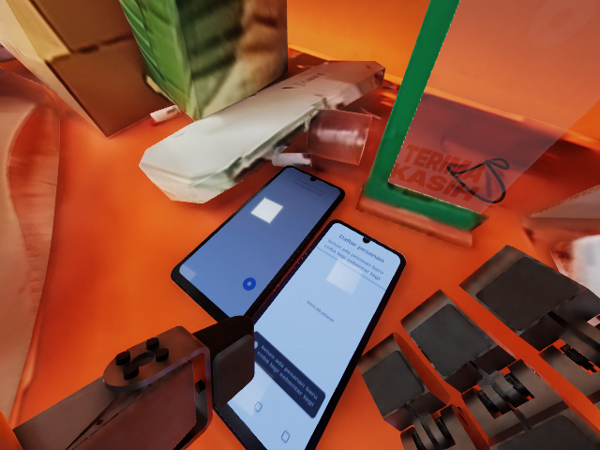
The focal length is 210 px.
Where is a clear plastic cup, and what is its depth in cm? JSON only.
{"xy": [342, 130], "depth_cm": 21.8}
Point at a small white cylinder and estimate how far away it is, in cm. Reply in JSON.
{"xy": [300, 157], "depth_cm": 24.0}
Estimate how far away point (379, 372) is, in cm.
9.4
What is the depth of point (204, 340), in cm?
8.3
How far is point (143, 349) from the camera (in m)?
0.07
